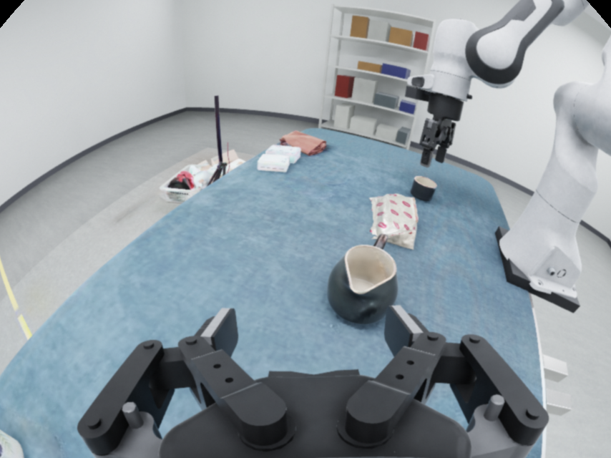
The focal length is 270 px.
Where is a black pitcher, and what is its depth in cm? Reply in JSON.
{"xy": [358, 277], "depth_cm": 36.8}
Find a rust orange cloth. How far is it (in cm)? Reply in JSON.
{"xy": [311, 142], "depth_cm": 72.4}
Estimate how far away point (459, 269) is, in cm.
40.9
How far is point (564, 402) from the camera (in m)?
0.253
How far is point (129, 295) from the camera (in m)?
0.318
